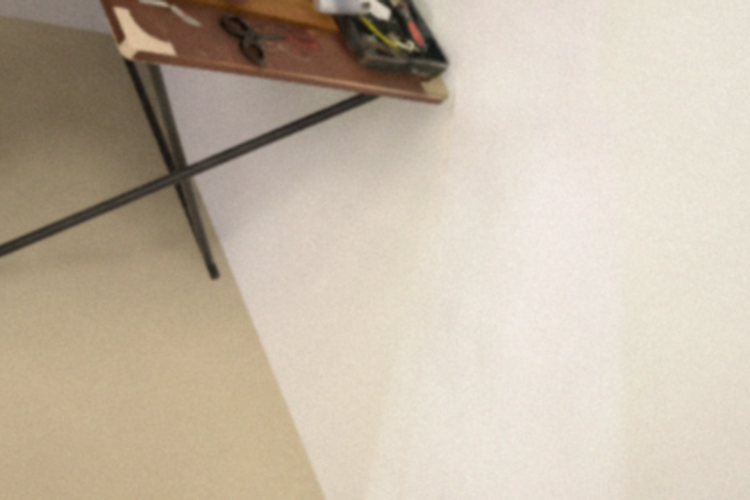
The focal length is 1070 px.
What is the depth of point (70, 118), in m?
2.481
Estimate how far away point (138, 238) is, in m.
2.393
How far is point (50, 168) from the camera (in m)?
2.350
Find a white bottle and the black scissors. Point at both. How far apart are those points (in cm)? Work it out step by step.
White bottle: at (345, 4), depth ~ 190.2 cm
Black scissors: at (247, 36), depth ~ 172.6 cm
Offset in the image plane ~ 18.8 cm
Depth offset = 190.2 - 172.6 = 17.6 cm
Total distance = sqrt(offset in the image plane**2 + depth offset**2) = sqrt(18.8**2 + 17.6**2) = 25.8 cm
